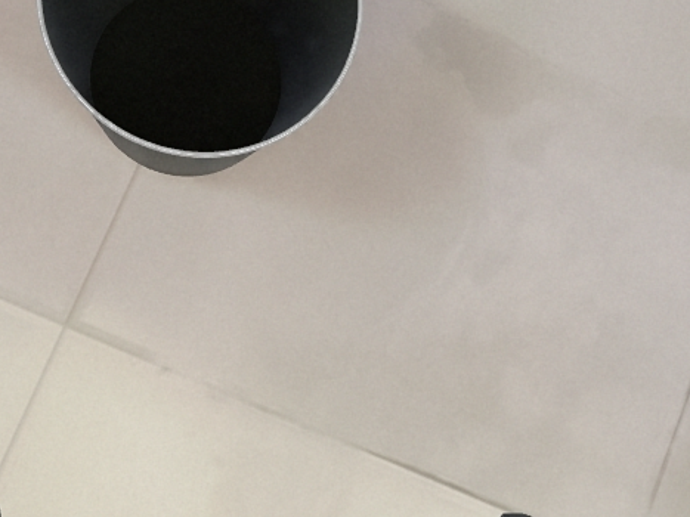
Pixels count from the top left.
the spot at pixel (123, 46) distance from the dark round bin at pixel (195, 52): 0.07 m
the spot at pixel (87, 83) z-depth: 1.02 m
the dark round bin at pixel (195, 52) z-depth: 1.06 m
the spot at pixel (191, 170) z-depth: 0.97 m
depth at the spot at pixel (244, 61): 1.07 m
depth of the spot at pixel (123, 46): 1.05 m
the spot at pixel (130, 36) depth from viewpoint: 1.05 m
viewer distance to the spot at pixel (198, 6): 1.06 m
